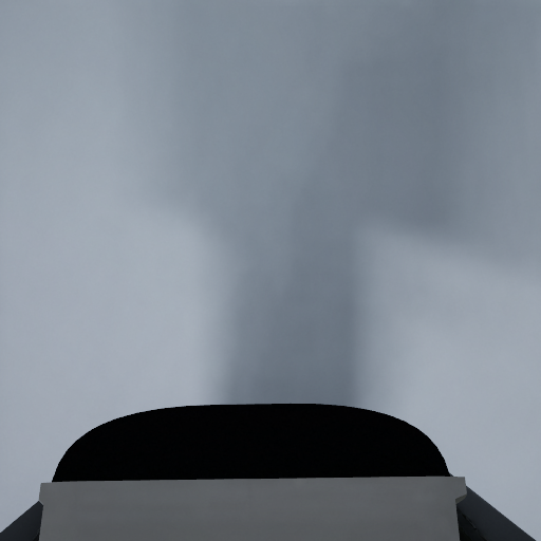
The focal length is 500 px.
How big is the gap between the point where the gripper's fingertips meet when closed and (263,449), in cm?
3.1

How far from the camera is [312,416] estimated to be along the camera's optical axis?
7.2 cm

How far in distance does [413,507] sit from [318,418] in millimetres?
17

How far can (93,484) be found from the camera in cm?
6.3

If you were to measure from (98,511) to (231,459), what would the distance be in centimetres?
1.7

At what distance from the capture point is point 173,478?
0.065m

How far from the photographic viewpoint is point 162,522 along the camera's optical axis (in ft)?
0.199

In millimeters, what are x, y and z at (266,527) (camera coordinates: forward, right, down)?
(60, 0, 31)

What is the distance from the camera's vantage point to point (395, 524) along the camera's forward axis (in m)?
0.060

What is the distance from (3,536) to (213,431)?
32mm

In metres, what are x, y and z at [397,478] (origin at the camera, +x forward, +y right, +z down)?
(0.063, 0.016, 0.026)

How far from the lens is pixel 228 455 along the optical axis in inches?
2.61

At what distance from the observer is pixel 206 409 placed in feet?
0.247

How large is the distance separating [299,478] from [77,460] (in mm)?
30

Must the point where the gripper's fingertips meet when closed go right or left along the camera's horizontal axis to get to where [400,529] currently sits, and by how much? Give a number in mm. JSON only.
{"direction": "right", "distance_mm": 18}

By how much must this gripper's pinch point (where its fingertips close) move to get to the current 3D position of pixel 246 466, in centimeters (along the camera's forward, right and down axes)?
(-2.8, -0.1, -1.5)

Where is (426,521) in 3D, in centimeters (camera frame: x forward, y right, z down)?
(6.0, 1.9, 3.0)

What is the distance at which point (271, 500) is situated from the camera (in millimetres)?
62

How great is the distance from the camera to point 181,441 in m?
0.068
